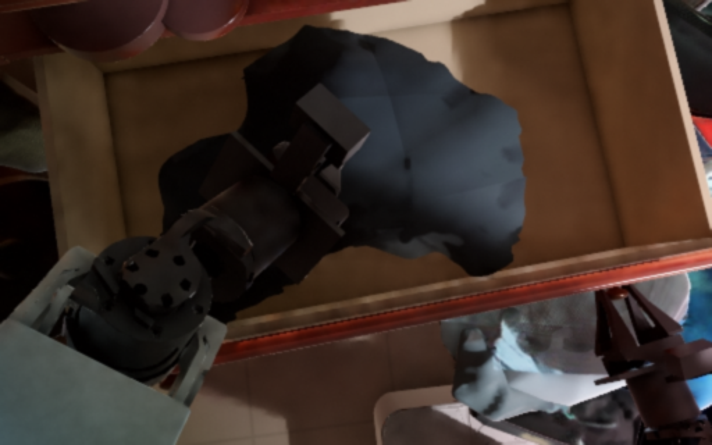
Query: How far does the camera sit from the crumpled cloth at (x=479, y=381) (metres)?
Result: about 0.933 m
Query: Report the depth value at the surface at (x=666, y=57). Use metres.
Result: about 0.579 m
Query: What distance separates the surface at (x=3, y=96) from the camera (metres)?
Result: about 1.092 m
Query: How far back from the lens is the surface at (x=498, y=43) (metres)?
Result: about 0.742 m
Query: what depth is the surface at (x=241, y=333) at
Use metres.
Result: about 0.525 m
